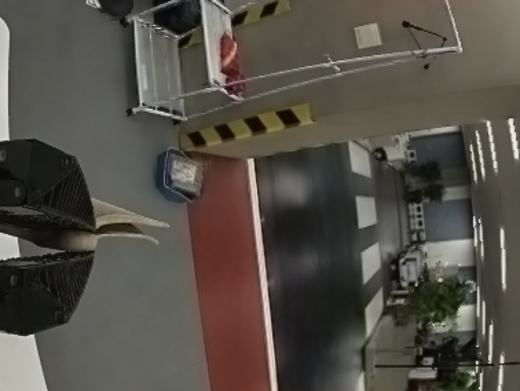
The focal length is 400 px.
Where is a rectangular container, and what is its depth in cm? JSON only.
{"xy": [196, 189], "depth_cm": 216.2}
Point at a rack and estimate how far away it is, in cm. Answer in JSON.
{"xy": [152, 73], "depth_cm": 194.5}
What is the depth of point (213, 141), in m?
2.13
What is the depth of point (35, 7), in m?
1.38
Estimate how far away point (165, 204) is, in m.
2.11
